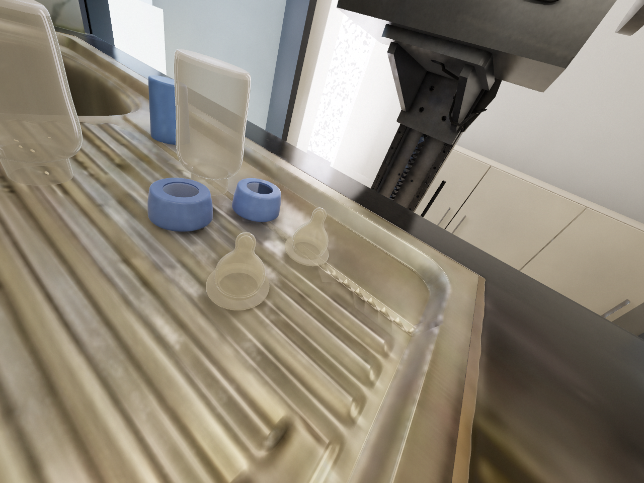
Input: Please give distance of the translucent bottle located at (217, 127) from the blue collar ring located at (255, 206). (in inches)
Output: 3
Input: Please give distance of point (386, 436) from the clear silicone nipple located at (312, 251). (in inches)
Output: 5
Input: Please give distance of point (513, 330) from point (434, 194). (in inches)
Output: 22
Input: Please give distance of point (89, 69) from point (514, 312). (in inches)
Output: 29
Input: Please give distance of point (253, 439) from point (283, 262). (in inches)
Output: 4
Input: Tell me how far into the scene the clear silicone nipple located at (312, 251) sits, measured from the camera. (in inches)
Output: 7
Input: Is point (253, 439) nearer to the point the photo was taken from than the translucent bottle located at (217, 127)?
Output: yes
